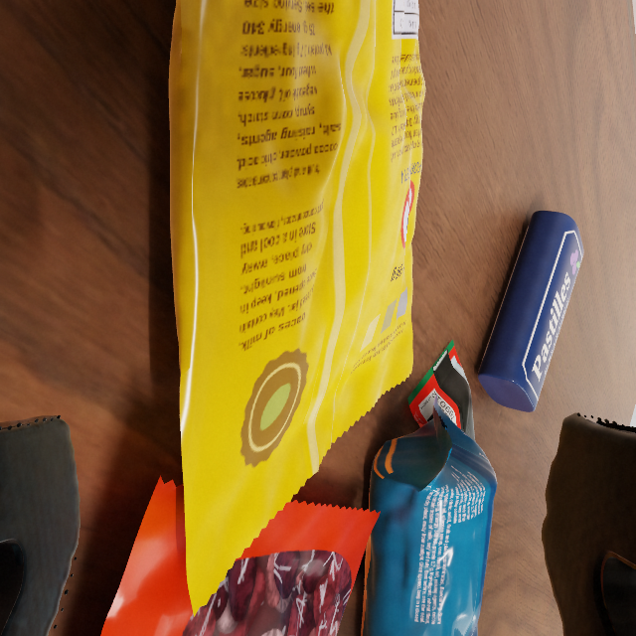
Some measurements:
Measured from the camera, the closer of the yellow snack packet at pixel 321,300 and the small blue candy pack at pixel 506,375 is the yellow snack packet.
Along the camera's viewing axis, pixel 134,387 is 14.2cm out.
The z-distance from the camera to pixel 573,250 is 31.5cm.
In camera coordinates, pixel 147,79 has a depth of 13.1cm.
